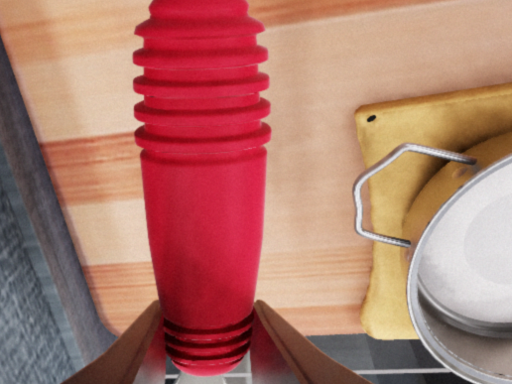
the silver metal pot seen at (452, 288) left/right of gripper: Right.
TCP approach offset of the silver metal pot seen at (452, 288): 5.7 centimetres.
